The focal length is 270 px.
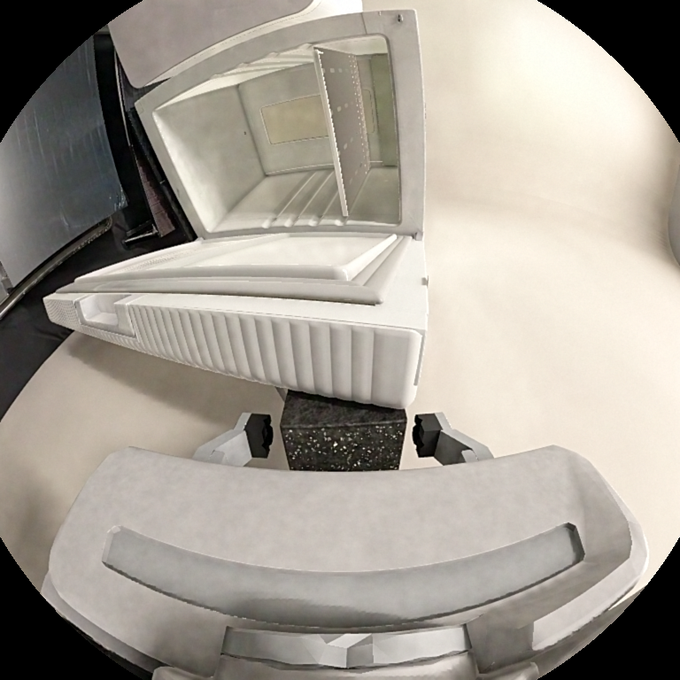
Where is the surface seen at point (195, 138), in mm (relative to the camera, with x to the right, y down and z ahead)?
(-267, -371, 351)

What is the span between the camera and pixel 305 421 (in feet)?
0.33

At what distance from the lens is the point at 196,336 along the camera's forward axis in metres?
0.11

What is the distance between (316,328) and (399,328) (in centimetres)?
2.8

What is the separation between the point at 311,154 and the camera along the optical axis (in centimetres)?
52.6

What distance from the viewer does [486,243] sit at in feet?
1.52

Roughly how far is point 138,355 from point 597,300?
69.5 centimetres

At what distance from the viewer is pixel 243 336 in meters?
0.10

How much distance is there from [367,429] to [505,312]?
28.2cm

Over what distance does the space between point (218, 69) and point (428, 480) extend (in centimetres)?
45.2

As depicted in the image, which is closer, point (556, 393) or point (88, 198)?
point (556, 393)

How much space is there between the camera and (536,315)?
0.928ft

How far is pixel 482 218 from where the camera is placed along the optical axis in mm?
598

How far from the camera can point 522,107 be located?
1.839 ft

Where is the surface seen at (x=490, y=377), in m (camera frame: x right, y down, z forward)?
(0.138, 0.035, 0.222)

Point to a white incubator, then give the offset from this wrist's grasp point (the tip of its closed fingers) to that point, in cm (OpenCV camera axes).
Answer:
(329,130), offset (-1.5, -31.9, 14.4)

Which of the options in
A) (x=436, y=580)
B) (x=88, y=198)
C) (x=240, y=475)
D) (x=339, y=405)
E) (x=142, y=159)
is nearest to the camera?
(x=436, y=580)

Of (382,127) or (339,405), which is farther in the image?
(382,127)
